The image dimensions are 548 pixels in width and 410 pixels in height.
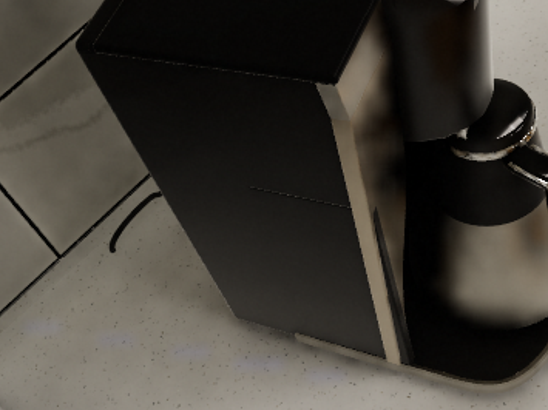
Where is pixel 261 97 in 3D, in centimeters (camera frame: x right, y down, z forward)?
(-0.7, -5.9, 47.3)

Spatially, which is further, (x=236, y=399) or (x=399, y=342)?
(x=236, y=399)

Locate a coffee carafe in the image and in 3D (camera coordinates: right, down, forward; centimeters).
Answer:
(504, 227), at (16.5, 1.7, 61.5)

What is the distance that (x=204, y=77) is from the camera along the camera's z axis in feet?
1.574

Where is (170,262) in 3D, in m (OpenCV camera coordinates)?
(-0.106, 0.059, 0.846)

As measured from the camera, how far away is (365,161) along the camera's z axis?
49.1 cm

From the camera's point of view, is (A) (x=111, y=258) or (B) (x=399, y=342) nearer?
(B) (x=399, y=342)

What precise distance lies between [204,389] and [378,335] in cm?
17.8

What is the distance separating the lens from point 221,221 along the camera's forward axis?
0.620m

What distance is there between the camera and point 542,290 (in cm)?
65.3

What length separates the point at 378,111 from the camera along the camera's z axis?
0.494 m

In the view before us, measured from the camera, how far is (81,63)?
0.788 m

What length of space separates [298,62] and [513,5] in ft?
1.865

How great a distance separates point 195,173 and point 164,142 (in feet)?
0.107

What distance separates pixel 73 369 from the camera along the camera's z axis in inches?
31.44

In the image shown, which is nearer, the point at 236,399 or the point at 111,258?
the point at 236,399

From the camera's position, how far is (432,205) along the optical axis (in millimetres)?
644

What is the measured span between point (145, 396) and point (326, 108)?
1.347 feet
